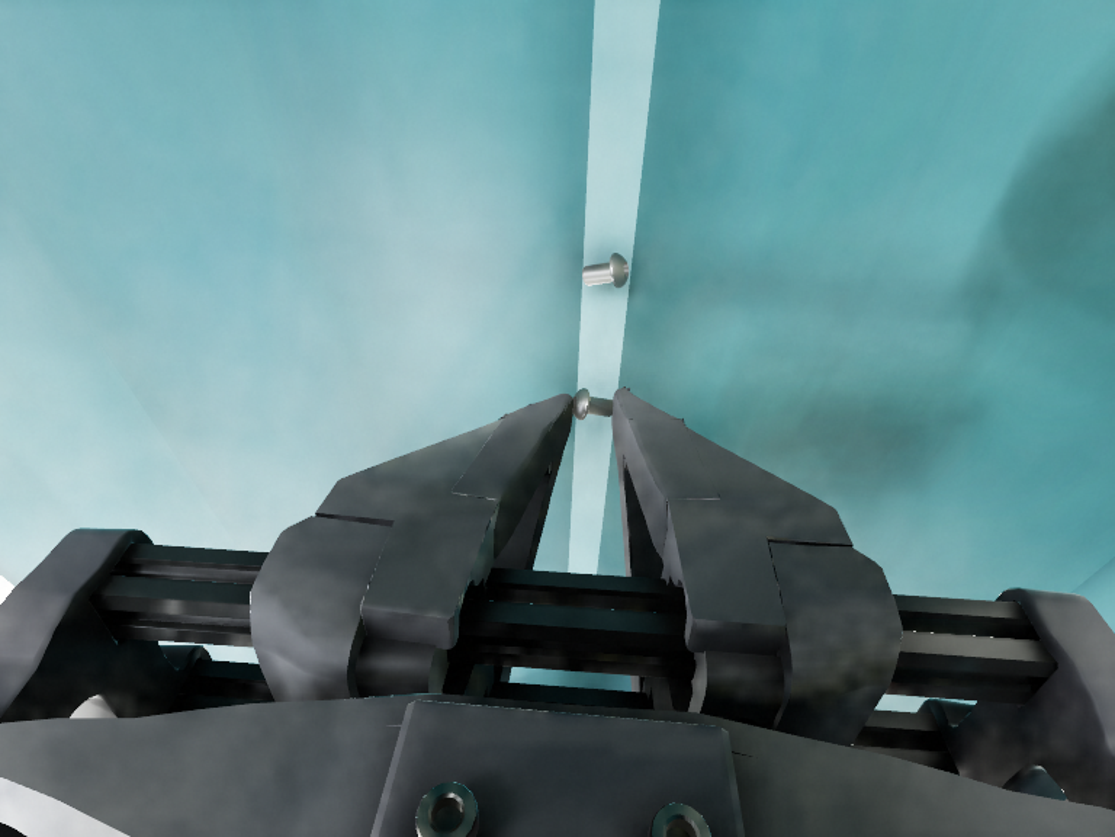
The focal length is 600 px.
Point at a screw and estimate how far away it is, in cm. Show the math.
Location: (620, 271)
Opposite edges: (582, 270), (628, 270)
Span in pixels = 628 - 582 = 46 px
Actual span ≈ 1.1 cm
Distance from the camera = focal length × actual span / span in pixels = 600 × 1.1 / 46 = 14.3 cm
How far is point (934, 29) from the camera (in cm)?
10.9
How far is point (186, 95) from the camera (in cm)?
12.8
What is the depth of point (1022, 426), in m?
0.175
